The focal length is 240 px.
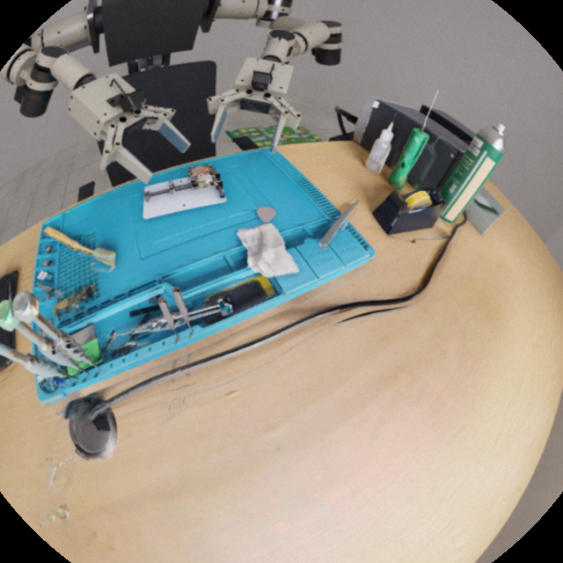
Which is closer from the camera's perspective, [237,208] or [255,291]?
[255,291]

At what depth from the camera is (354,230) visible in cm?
33.1

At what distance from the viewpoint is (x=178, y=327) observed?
0.736 ft

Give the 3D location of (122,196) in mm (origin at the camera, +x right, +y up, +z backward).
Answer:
(-254, 136, -314)

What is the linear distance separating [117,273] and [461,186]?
55.4 centimetres

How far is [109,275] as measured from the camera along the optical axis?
24.1 cm

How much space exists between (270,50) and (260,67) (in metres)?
0.061

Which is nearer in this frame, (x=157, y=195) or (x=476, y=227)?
(x=157, y=195)

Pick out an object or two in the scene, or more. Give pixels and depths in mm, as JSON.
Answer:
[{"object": "phone motherboard", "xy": [201, 178], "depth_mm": 321}, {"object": "tall screwdriver", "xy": [27, 303], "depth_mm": 81}, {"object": "black cable", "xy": [248, 347], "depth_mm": 206}, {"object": "black tape dispenser", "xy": [398, 219], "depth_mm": 323}, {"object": "white board holder", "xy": [178, 192], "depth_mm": 323}, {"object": "green spray can", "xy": [486, 157], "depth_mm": 264}]

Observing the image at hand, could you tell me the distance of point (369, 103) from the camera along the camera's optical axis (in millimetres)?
416

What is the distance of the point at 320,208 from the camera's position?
346 millimetres

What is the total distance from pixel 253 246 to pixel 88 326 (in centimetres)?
21.0

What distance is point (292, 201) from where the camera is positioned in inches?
13.73

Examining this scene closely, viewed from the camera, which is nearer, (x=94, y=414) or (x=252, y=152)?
(x=94, y=414)

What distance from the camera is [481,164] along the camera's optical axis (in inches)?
10.92

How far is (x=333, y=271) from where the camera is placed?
0.271m

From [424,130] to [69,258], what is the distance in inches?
25.05

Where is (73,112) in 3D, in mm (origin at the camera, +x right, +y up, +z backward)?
(-277, 226, -179)
